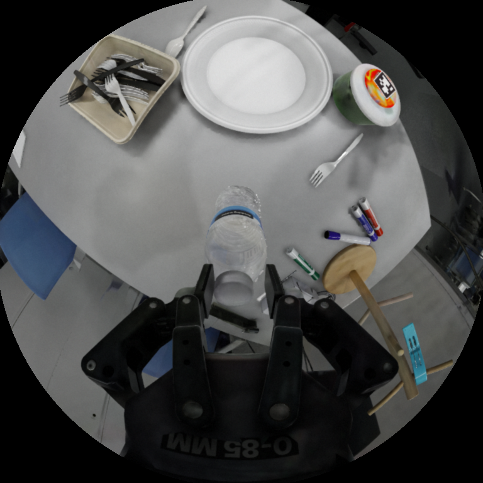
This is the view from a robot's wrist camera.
### Fingertips to the wooden mug stand at (363,262): how far? Report lengths in cm. No need to be exact. Answer in JSON.
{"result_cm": 38}

### Fingertips to the black plastic utensil at (134,83): how far? Report lengths in cm. No need to be exact. Answer in JSON.
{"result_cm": 33}

### Fingertips to the white round plate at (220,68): how far? Report lengths in cm. No need to be exact. Answer in JSON.
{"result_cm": 29}

